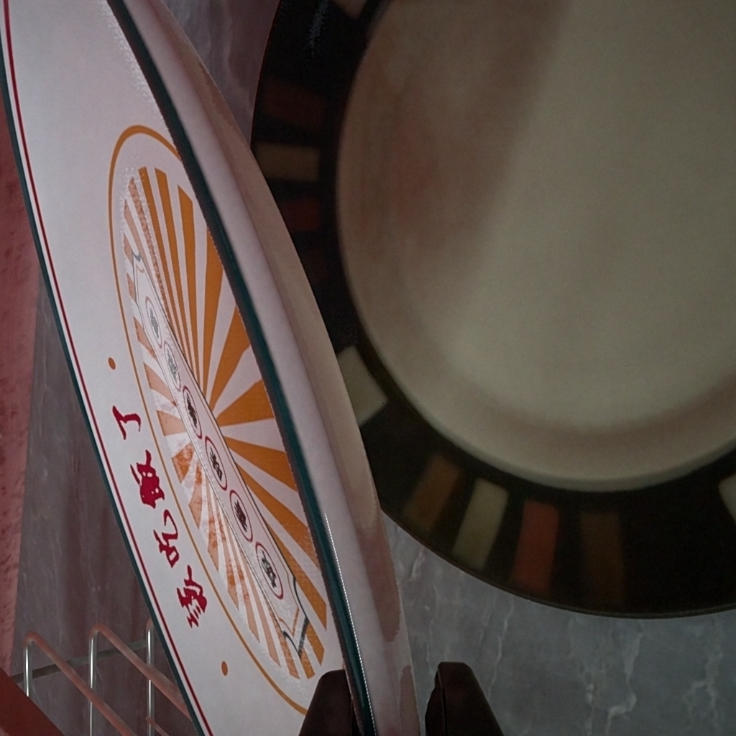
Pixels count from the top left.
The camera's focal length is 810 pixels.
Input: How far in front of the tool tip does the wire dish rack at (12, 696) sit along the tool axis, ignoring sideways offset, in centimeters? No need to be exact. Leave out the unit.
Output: 13
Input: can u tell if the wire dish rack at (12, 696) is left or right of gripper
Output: left
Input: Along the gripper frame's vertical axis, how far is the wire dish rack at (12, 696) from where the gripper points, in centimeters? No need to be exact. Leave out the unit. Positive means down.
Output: 17
